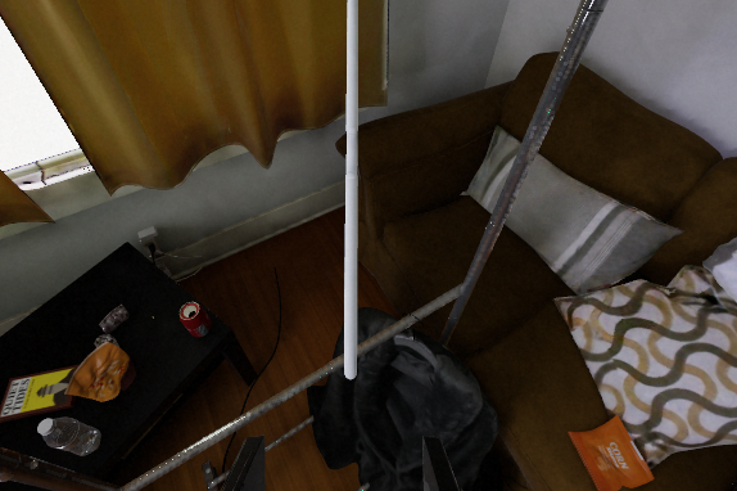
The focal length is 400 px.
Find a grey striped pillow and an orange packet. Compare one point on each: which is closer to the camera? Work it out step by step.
Grey striped pillow: at (605, 248), depth: about 119.1 cm
Orange packet: at (613, 450), depth: about 96.1 cm
Compare the depths: 96.1 < 119.1
Answer: orange packet
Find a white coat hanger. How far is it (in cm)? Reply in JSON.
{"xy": [349, 296], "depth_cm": 19.8}
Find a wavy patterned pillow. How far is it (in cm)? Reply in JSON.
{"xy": [656, 337], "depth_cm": 98.8}
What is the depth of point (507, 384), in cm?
109.3
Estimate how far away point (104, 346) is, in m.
1.067
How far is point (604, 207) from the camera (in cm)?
120.8
